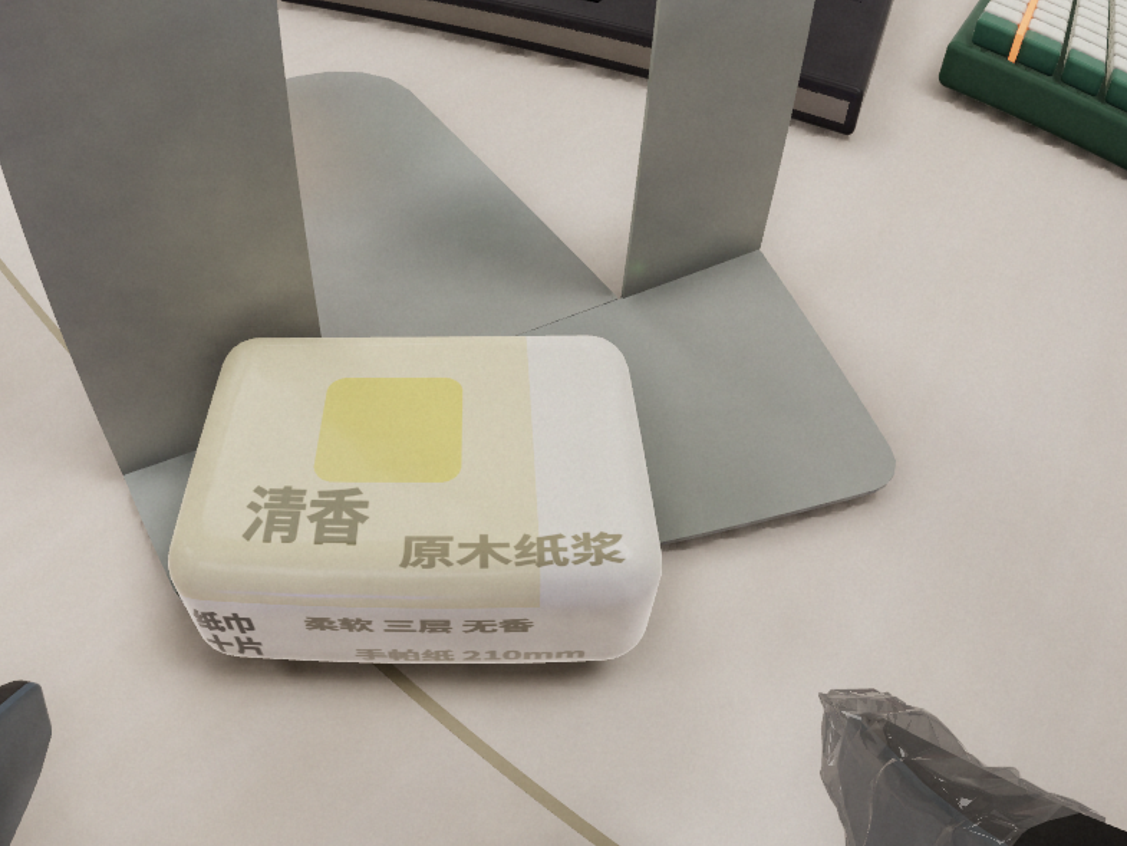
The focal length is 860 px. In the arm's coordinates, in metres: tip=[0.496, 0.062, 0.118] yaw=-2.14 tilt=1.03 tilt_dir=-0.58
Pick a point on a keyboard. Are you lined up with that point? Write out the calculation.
Keyboard: pixel (1071, 46)
Going straight down, the gripper lands at: (444, 844)
Error right in the image ≈ 0.230 m
Error up in the image ≈ 0.240 m
Image right, in the arm's axes = (cos(yaw), sin(yaw)) = (cos(-2.14), sin(-2.14)) = (-0.539, -0.842)
Image up, in the arm's axes = (-sin(yaw), cos(yaw)) = (0.842, -0.539)
Move = error right × image right + error up × image up = 0.230 × (-0.539, -0.842) + 0.240 × (0.842, -0.539) = (0.078, -0.323) m
New position = tip + move = (0.496, 0.062) + (0.078, -0.323) = (0.574, -0.261) m
Distance to move = √(0.078² + (-0.323)²) = 0.332 m
Lined up (within 0.02 m)? 0.332 ≥ 0.02, so no
